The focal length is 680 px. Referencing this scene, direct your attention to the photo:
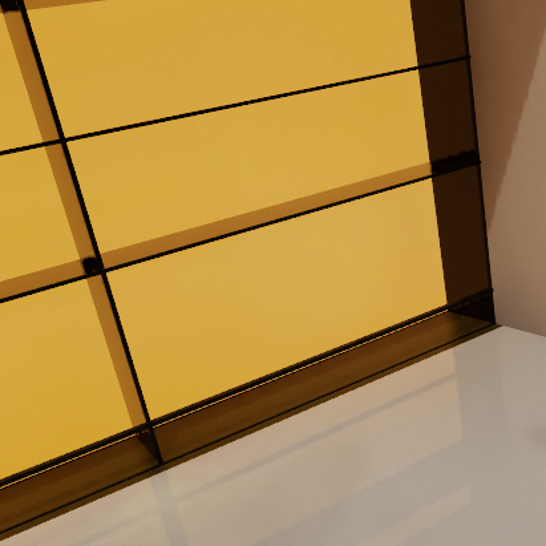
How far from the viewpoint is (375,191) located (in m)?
0.996

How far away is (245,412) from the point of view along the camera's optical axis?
1.008 m

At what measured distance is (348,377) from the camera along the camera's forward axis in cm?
105.2

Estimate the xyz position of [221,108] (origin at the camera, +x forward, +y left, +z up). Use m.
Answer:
(0.878, 0.063, 0.200)

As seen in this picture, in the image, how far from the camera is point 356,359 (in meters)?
1.118

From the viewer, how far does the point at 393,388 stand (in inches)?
38.58

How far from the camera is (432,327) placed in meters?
1.187

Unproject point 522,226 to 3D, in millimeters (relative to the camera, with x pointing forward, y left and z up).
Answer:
(1032, -378, 68)

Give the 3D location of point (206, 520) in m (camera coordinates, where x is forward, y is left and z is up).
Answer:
(0.751, 0.075, -0.280)

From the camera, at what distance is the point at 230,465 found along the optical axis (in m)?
0.861

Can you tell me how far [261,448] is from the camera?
889 mm

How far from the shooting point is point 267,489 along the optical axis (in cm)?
78.6
